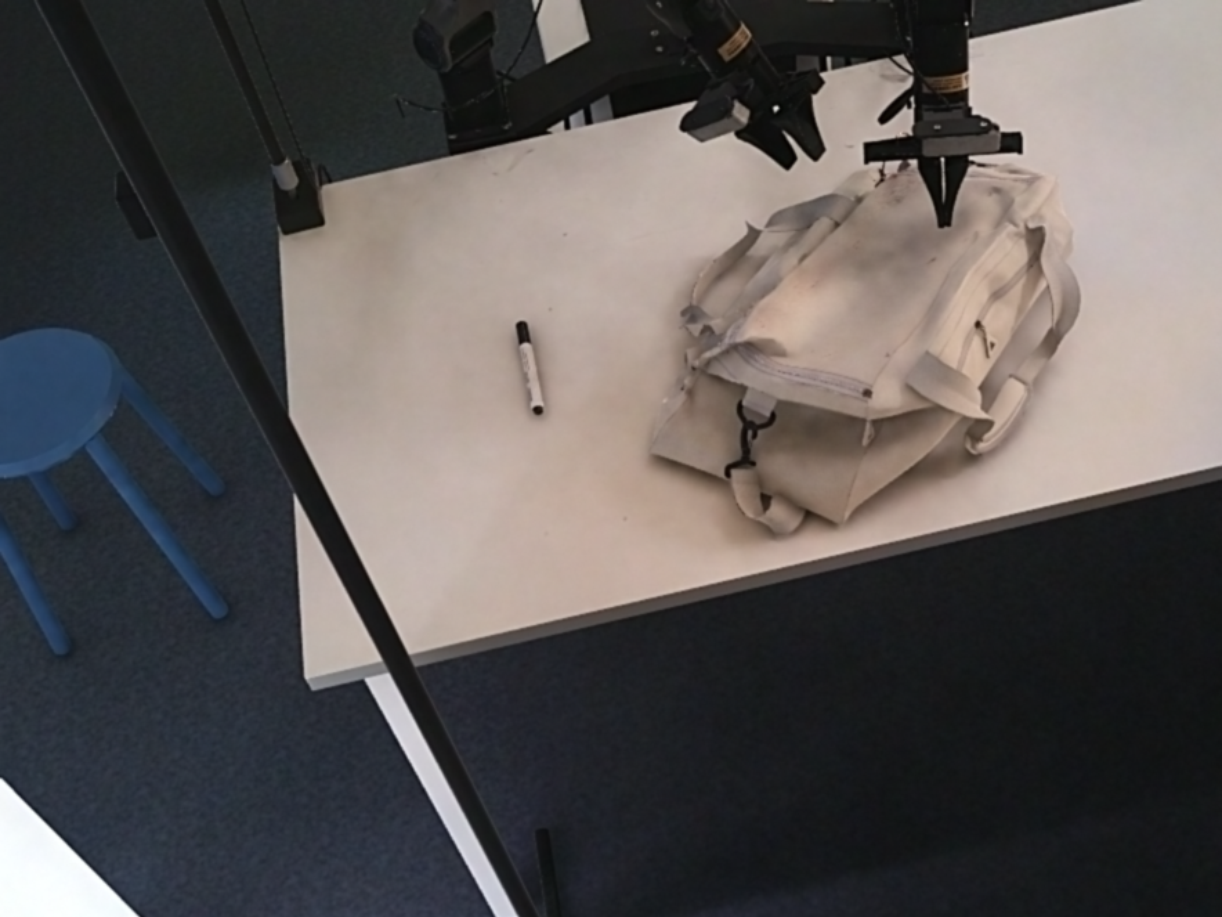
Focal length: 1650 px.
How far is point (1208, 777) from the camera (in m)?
2.301
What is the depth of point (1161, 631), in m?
2.447
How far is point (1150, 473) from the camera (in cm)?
169.6
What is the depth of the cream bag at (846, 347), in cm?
179.3
